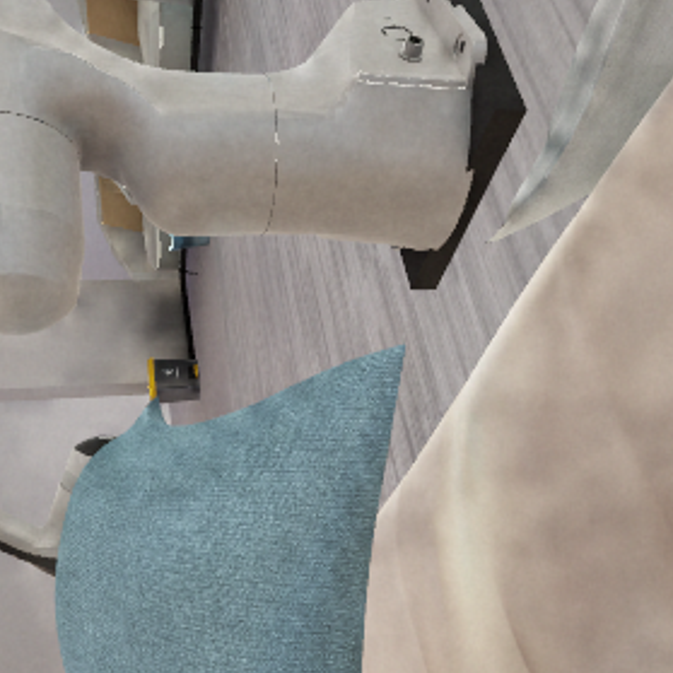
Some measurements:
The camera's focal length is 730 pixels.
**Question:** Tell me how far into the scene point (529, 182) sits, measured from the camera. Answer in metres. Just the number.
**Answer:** 0.674

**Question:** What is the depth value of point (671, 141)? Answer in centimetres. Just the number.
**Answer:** 48.2

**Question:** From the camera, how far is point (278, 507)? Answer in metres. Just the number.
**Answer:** 0.257

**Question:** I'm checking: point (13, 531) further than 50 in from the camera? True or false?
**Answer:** false

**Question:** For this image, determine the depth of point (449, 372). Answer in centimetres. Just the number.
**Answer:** 163.8

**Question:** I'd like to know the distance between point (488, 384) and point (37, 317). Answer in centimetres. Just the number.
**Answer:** 36.8

